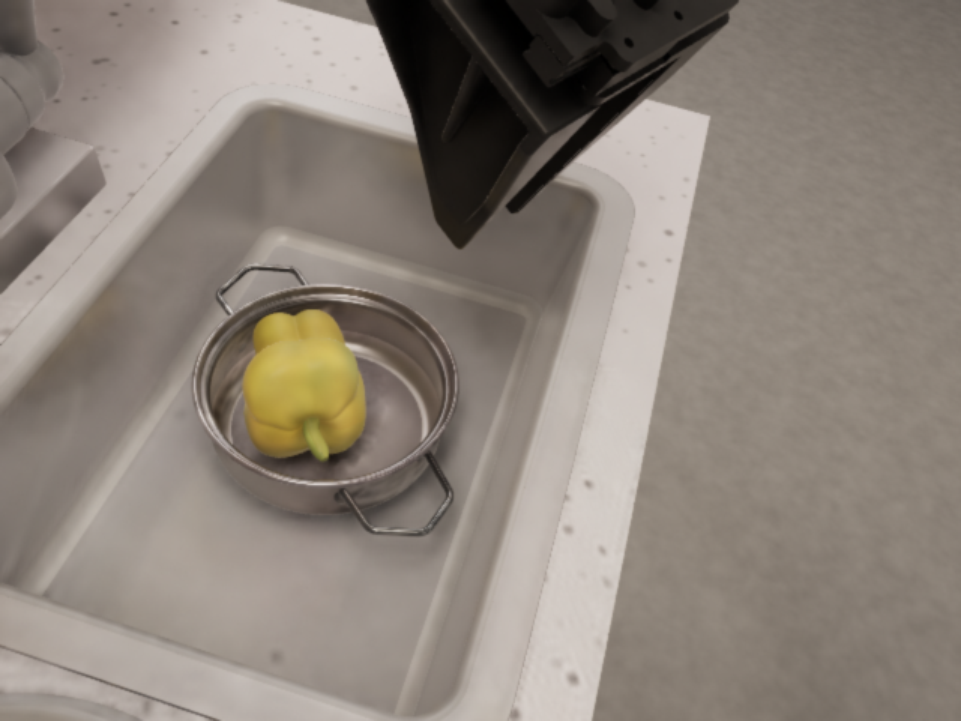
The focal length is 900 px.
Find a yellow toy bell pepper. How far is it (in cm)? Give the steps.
Pixel: (290, 394)
Endpoints: (243, 390), (363, 383)
Apparent size = √((363 - 243)² + (390 - 383)²) = 120 px
True size ≈ 4.6 cm
Distance = focal length × true size / apparent size = 900 × 4.6 / 120 = 34.5 cm
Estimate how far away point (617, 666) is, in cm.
89.3
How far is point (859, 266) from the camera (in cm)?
136.1
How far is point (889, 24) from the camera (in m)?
1.919
